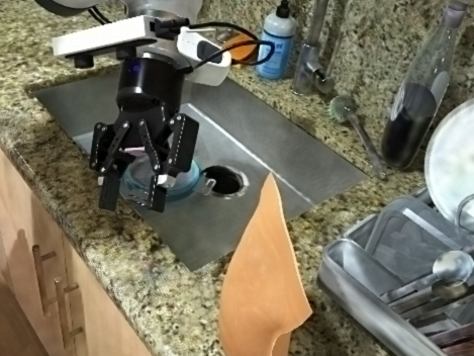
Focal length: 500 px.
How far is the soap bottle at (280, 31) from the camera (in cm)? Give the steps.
Real size ≈ 6.1 cm
Endpoints: (264, 28), (293, 34)
Size in pixels = √((293 − 264)² + (34 − 28)²) = 30 px
Distance = focal length × real size / size in pixels = 500 × 6.1 / 30 = 101.7 cm
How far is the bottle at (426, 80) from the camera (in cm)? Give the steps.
Real size ≈ 23.8 cm
Endpoints: (390, 166), (449, 27)
Size in pixels = √((449 − 390)² + (166 − 27)²) = 151 px
Distance = focal length × real size / size in pixels = 500 × 23.8 / 151 = 78.8 cm
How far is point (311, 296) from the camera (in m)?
0.631
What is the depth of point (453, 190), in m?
0.693
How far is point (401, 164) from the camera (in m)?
0.848
